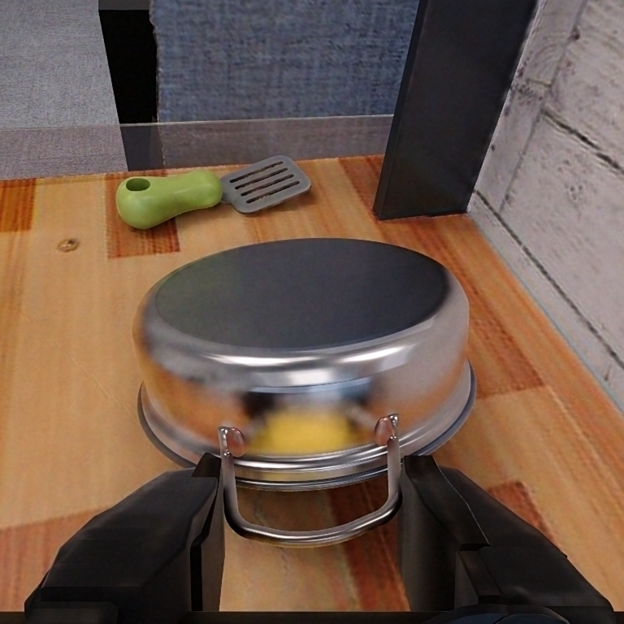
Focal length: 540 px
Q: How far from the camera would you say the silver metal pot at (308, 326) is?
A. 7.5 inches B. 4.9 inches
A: B.
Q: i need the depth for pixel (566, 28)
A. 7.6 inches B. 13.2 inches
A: A.
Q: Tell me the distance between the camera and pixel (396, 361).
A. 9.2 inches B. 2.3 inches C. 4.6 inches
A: C.
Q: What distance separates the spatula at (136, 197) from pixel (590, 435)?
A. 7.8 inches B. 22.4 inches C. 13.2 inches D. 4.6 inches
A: A.
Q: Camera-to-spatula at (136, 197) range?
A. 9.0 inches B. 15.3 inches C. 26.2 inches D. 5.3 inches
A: A.
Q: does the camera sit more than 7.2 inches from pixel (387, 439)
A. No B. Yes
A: A.
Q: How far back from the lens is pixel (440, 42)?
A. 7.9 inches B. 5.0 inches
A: A.
